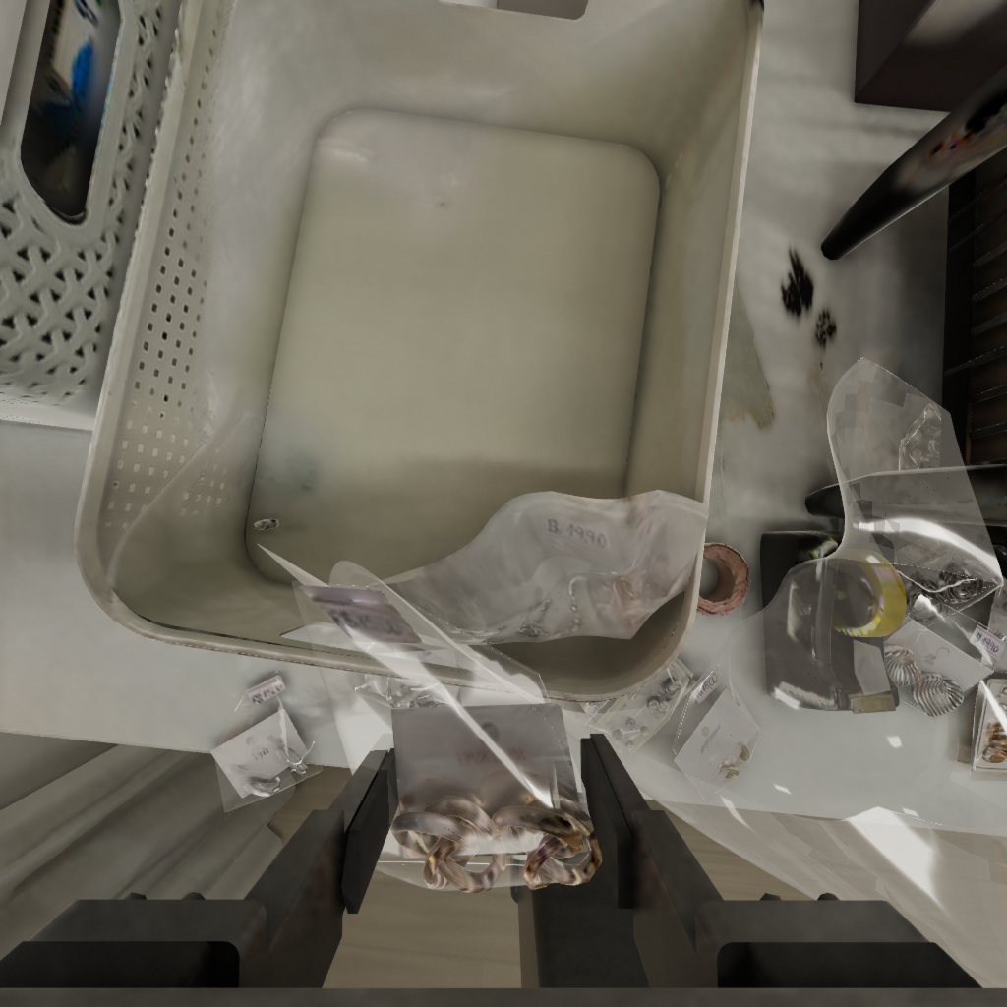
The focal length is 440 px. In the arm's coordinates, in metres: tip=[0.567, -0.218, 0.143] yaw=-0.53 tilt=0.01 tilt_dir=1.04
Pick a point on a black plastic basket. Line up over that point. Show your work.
Black plastic basket: at (957, 157)
Going straight down, the gripper lands at: (496, 686)
Error right in the image ≈ 0.232 m
Error up in the image ≈ 0.257 m
Image right, in the arm's axes = (cos(yaw), sin(yaw)) = (cos(-0.53), sin(-0.53)) = (0.863, -0.506)
Image up, in the arm's axes = (-sin(yaw), cos(yaw)) = (0.506, 0.863)
Move = error right × image right + error up × image up = 0.232 × (0.863, -0.506) + 0.257 × (0.506, 0.863) = (0.330, 0.104) m
New position = tip + move = (0.567, -0.218) + (0.330, 0.104) = (0.897, -0.114) m
Distance to move = √(0.330² + 0.104²) = 0.346 m
Lined up before moving (within 0.02 m)? 0.346 ≥ 0.02, so no
